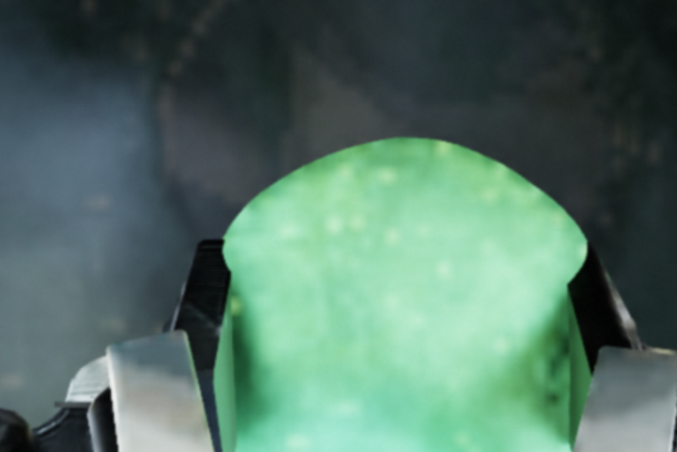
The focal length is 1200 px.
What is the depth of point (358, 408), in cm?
16.2
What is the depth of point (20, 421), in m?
0.142
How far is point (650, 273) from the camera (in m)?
0.238
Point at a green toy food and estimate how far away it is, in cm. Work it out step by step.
Location: (389, 285)
Edges: (232, 341), (568, 341)
Apparent span = 568 - 232 = 336 px
Physical span ≈ 4.8 cm
Depth = focal length · physical span / apparent span = 1200 · 4.8 / 336 = 17.1 cm
